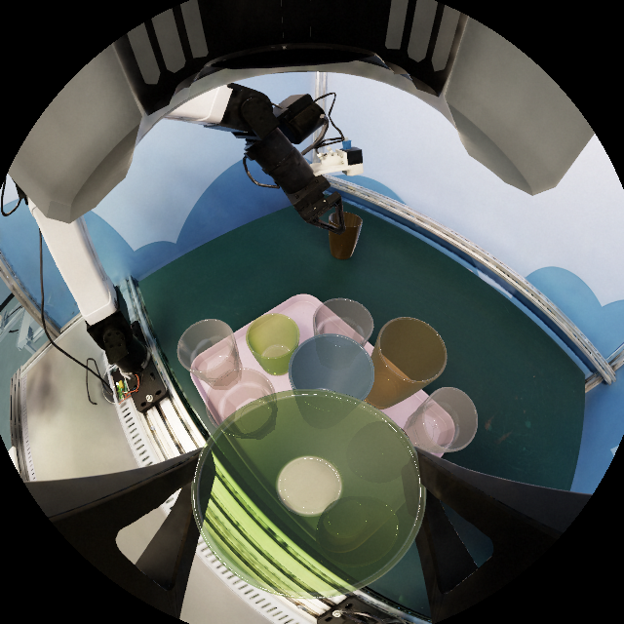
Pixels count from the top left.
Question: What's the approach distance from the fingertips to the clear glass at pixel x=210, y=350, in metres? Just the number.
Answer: 0.26

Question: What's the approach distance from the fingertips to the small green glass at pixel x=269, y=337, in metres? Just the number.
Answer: 0.29

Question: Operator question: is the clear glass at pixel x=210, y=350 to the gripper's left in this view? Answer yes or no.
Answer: yes

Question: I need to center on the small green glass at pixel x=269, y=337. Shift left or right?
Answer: left

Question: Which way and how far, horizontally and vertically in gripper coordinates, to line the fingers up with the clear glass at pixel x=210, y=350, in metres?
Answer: left by 0.16; down by 0.02

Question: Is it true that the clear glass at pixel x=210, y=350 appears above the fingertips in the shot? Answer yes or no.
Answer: yes

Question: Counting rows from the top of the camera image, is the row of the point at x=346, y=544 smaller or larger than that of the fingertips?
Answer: larger

